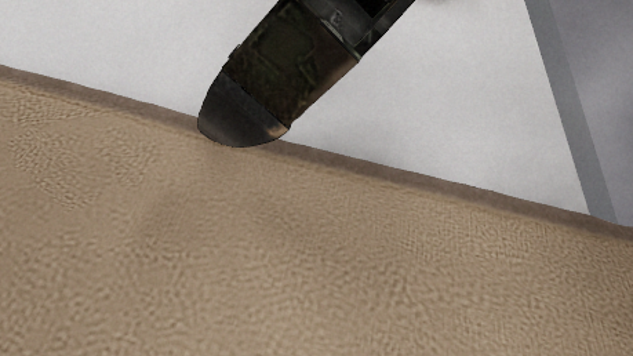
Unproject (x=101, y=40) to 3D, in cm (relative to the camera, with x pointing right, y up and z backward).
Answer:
(-13.1, 8.3, -25.5)

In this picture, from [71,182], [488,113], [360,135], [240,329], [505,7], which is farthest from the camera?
[505,7]

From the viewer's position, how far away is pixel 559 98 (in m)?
1.531

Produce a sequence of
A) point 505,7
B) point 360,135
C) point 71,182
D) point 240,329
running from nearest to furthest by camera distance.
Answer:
point 240,329, point 71,182, point 360,135, point 505,7

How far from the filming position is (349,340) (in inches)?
6.11

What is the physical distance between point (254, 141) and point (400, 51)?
183 millimetres

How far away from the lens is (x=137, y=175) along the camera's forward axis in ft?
0.598

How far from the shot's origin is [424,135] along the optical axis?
249mm

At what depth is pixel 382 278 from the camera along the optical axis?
17.1 centimetres

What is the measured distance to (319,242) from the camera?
0.177 metres

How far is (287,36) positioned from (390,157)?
13.4 cm

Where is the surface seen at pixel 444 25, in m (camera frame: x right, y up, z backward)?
(0.092, 0.110, -0.316)

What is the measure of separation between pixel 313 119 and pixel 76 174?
124 millimetres

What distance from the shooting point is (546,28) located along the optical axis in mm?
1774

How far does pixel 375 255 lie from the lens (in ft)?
0.578

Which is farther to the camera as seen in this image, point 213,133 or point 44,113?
point 44,113

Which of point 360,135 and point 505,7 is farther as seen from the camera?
point 505,7

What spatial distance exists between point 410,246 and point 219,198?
3.25 inches

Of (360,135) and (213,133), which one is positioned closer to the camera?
(213,133)

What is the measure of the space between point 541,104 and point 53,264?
0.282 m

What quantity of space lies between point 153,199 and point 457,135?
170mm

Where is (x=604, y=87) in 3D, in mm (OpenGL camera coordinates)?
(1030, 325, -1601)

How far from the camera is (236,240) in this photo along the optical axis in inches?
6.78
